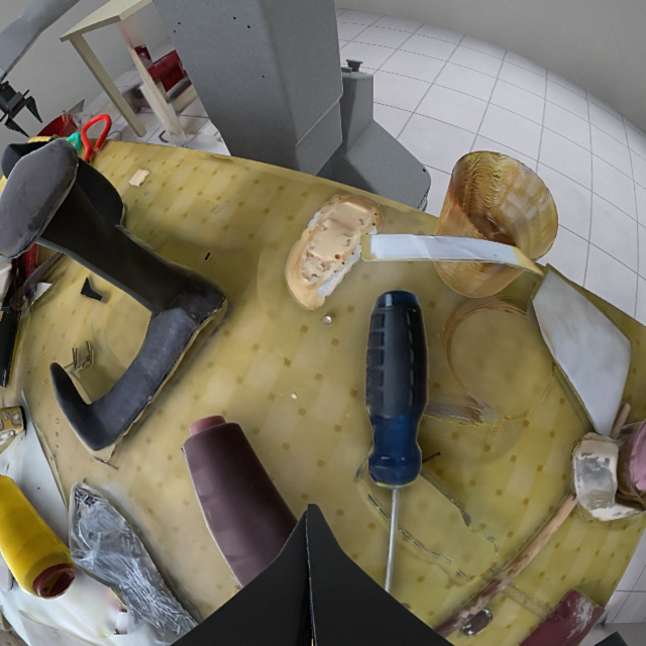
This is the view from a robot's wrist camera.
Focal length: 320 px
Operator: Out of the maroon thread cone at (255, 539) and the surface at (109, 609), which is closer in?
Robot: The maroon thread cone at (255, 539)
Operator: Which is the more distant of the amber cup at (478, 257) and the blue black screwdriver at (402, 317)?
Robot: The blue black screwdriver
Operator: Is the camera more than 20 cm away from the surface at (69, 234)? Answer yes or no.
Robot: No
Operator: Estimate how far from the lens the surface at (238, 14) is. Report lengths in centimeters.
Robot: Approximately 23.0 cm
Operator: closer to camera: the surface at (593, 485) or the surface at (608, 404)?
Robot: The surface at (593, 485)
